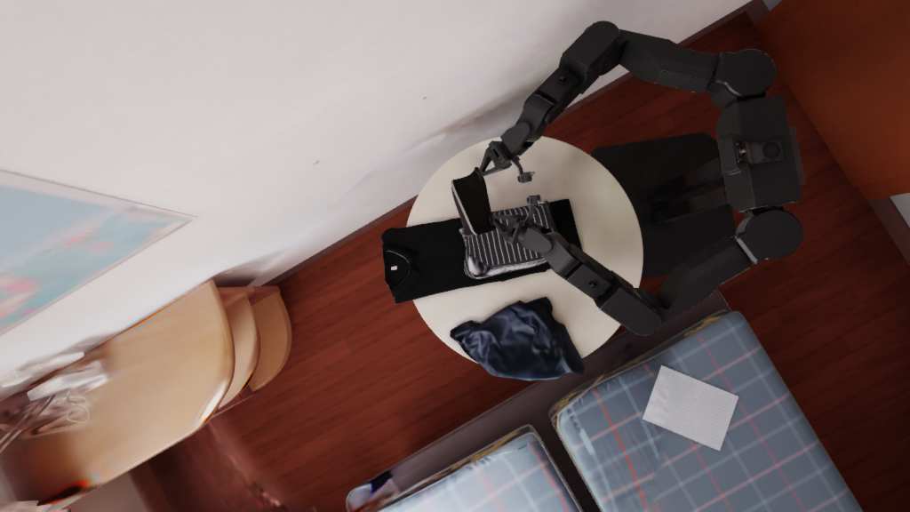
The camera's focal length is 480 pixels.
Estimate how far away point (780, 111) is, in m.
1.149
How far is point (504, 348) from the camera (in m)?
1.585
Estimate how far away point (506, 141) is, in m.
1.226
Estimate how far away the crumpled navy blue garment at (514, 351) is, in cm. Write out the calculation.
Physical span ≈ 30.9 cm
Opposite edges: (480, 365), (567, 330)
Apparent span = √((567 - 480)² + (365 - 330)²) = 94 px
Depth = focal length · physical span / apparent span = 480 · 30.9 / 94 = 157.8 cm
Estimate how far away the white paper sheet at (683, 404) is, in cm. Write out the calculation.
Physical span ≈ 30.0 cm
Opposite edges: (651, 392), (729, 423)
Apparent span = √((729 - 651)² + (423 - 392)²) = 84 px
Depth = focal length · physical span / apparent span = 480 · 30.0 / 84 = 171.4 cm
